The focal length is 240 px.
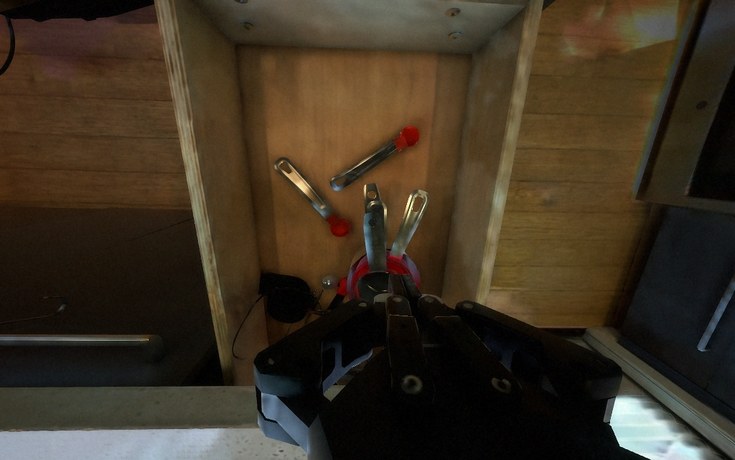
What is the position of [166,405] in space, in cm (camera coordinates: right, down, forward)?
(-16.5, 14.3, 19.3)

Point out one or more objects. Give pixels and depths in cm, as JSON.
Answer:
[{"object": "cabinet", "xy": [63, 234], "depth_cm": 62.3}, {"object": "red measuring spoon", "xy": [352, 172], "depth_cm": 26.7}, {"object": "large red measuring cup", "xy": [408, 229], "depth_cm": 24.4}]

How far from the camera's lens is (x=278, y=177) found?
10.76 inches

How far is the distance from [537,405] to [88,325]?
46.7 cm

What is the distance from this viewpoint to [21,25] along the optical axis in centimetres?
83.7

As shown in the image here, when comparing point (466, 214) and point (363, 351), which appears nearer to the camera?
point (363, 351)

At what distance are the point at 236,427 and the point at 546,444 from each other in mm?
226

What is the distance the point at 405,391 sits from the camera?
0.064 m

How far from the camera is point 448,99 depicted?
0.256 metres

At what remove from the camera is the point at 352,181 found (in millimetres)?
271

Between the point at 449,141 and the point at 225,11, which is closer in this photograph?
the point at 225,11

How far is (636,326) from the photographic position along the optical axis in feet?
3.642

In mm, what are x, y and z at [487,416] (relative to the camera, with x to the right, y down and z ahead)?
(32, 50, 63)

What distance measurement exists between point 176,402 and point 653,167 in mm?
1612

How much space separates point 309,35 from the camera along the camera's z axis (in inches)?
8.53

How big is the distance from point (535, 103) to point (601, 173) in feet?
1.488

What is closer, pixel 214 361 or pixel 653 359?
pixel 214 361

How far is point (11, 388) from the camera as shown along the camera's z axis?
0.666ft
